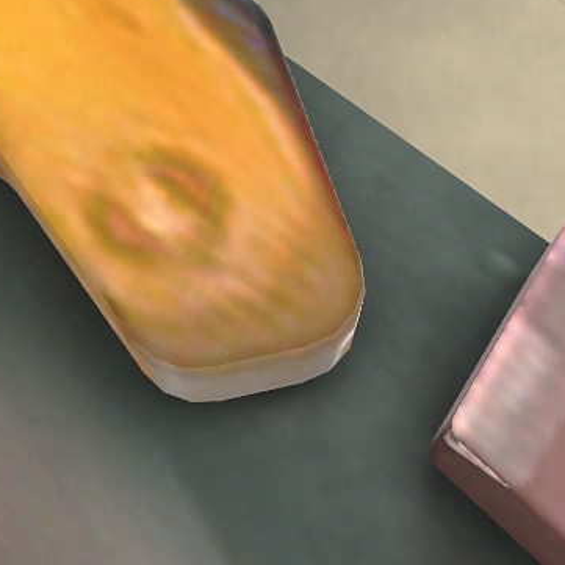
[request] Find the depth of the spot at pixel [63, 249].
[reply] 16.8 centimetres.
[request] Not the pixel distance, the real one: how far is the yellow-orange handle at pixel [226, 249] from the spot at pixel [564, 75]?
[reply] 114.2 centimetres.
[request] The spot at pixel [183, 104] and the spot at pixel [517, 63]: which of them is farther from the lens?
[reply] The spot at pixel [517, 63].
[request] Check which of the spot at pixel [266, 367] and the spot at pixel [338, 89] is farther from the camera.
[reply] The spot at pixel [338, 89].
[request] Is the yellow-orange handle at pixel [226, 249] at less than 7 centimetres from the camera? Write 1 for yes and 0 for no.
[reply] 0
